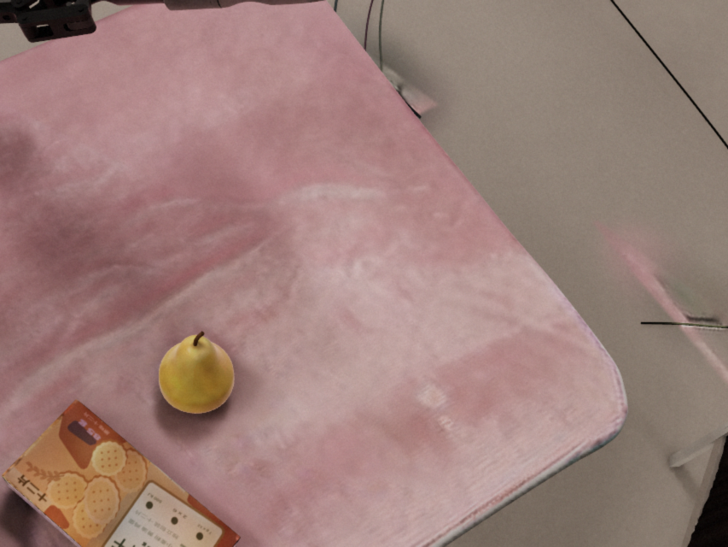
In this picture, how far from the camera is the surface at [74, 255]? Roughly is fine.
Looks like 1.02 meters.
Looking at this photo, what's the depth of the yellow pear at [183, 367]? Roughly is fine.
The yellow pear at [183, 367] sits about 0.91 meters away.
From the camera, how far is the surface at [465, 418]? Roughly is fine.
Looks like 1.01 meters.
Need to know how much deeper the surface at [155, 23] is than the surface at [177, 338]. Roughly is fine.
Approximately 0.16 meters.
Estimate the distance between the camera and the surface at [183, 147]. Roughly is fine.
It's roughly 1.09 meters from the lens.
